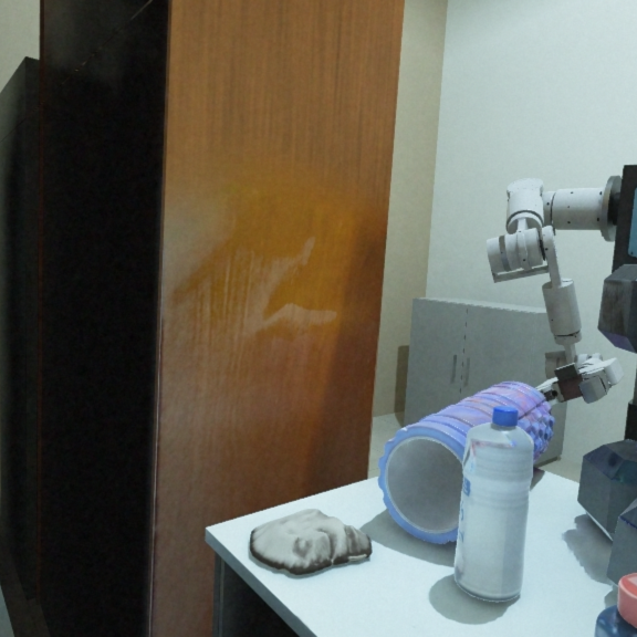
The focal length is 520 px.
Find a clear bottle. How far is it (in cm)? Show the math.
Pixel: (505, 515)
Edge pixels: (487, 600), (501, 425)
Size in pixels = sqrt((501 - 487)**2 + (600 - 425)**2) = 176 px
Real size ~ 16.4 cm
Distance = focal length * real size / size in pixels = 520 * 16.4 / 176 = 48.5 cm
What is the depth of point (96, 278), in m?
1.01
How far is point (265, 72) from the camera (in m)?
0.76
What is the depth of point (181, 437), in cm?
74.0
